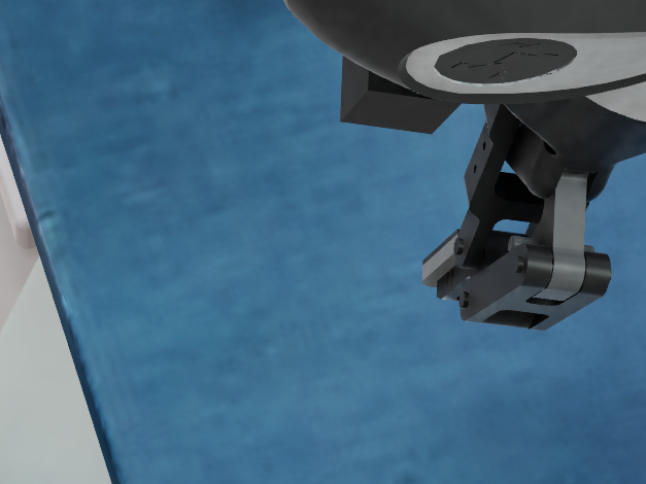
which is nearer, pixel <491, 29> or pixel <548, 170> pixel <491, 29>
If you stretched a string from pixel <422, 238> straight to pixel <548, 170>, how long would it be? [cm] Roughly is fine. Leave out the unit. 24
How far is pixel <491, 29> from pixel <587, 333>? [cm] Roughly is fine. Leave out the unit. 43
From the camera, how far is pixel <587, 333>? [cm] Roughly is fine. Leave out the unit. 123
